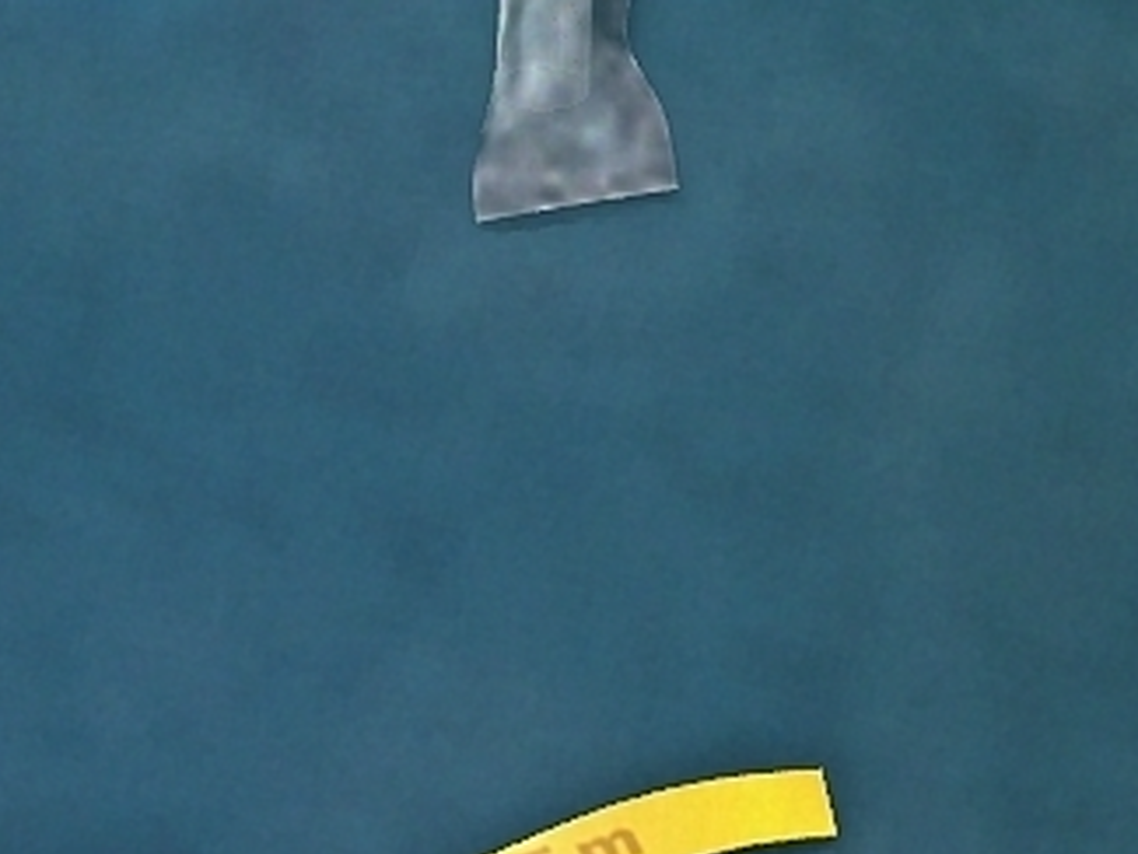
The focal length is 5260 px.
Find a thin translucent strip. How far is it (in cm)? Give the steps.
Position in the image: (576, 152)
Edges: (486, 112), (650, 84)
Span in the image = sqrt((650 - 486)^2 + (112 - 84)^2) = 166 px
Real span ≈ 2.0 cm
Depth = focal length * real span / span in the image = 5260 * 2.0 / 166 = 63.4 cm
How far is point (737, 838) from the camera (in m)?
0.596
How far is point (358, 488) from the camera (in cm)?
62.3
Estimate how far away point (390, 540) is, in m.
0.621
